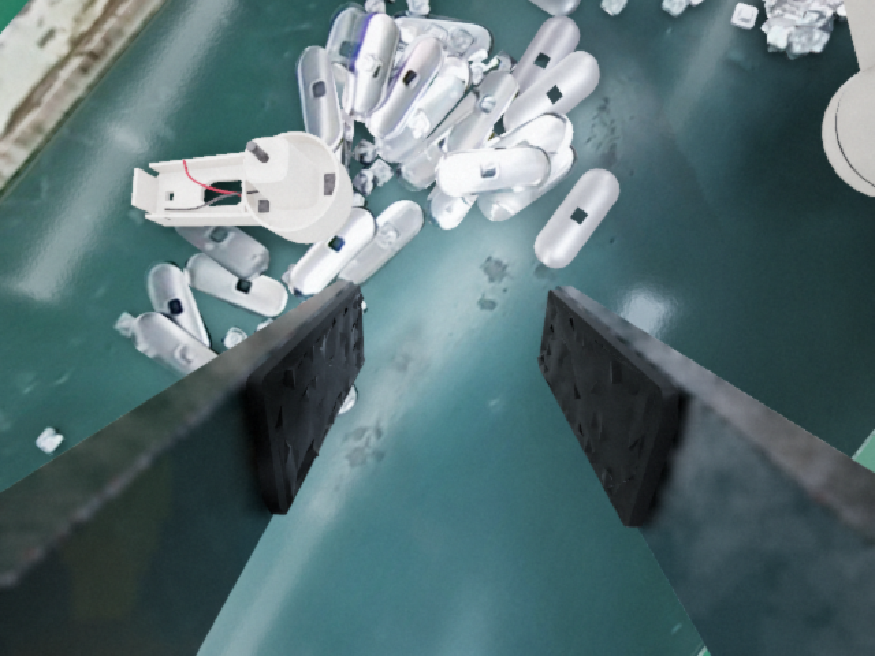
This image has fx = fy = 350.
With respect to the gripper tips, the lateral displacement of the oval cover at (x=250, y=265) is four inches left.
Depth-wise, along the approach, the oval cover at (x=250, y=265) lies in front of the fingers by three inches.
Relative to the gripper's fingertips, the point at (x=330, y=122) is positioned two inches left, three inches up and four inches forward.
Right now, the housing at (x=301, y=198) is four inches from the gripper tips.
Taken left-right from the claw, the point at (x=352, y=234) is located two inches left.
